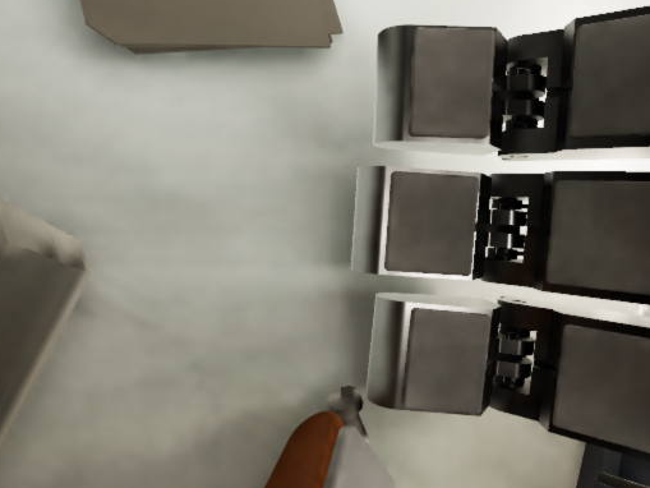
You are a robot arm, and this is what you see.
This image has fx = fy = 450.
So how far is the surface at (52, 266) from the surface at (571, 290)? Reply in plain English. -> About 4.5 inches.
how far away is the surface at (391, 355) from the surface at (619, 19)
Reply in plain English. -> Around 3.8 inches.
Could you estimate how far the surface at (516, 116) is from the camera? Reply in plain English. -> Estimated at 4.7 inches.
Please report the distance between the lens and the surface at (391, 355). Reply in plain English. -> Roughly 4.6 inches from the viewpoint.
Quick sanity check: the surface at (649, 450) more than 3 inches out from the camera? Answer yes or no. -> Yes
